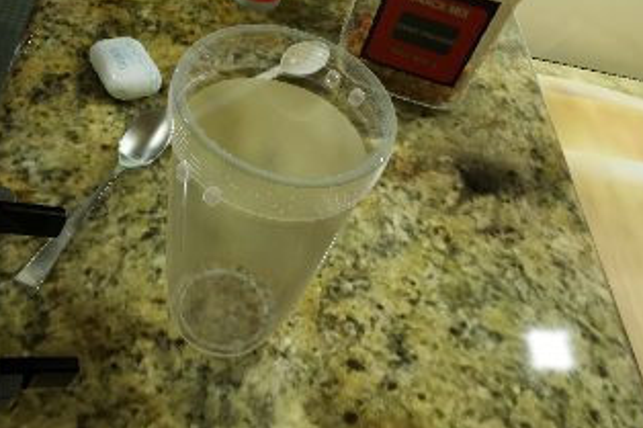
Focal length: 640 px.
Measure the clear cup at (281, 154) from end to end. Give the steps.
Actual span ≈ 15.7 cm
Edges: (281, 26), (281, 323)
Span in pixels = 323 - 26 = 297 px
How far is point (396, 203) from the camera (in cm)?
52.2
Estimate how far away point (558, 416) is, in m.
0.443
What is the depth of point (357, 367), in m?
0.426
